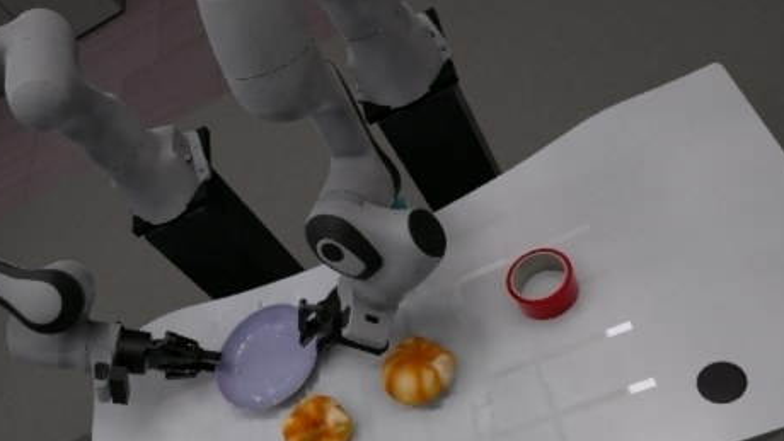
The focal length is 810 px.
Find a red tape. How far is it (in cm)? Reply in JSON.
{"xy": [537, 256], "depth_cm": 117.8}
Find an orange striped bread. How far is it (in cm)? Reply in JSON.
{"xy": [324, 423], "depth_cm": 120.7}
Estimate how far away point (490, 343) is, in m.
1.188
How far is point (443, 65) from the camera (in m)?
1.373
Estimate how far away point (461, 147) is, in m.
1.465
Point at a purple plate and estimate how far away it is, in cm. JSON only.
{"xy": [249, 363], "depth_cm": 138.2}
